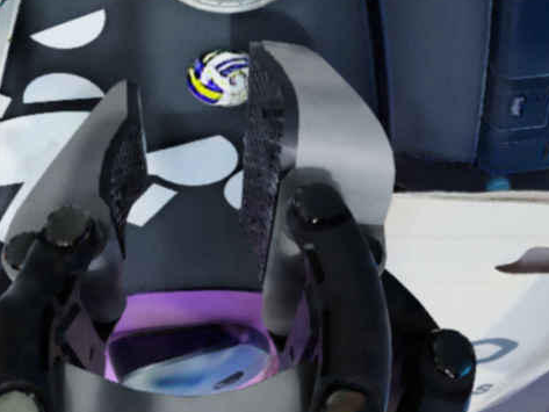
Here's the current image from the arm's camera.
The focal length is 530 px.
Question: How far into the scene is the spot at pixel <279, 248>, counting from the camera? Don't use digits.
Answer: eighty-nine millimetres

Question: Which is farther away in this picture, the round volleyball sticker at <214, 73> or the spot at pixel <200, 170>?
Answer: the spot at pixel <200, 170>

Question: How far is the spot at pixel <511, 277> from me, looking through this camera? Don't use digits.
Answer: one hundred eighty-five millimetres

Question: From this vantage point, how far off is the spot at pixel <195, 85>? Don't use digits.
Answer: one hundred thirty-four millimetres

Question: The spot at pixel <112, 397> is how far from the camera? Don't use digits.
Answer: sixty-seven millimetres

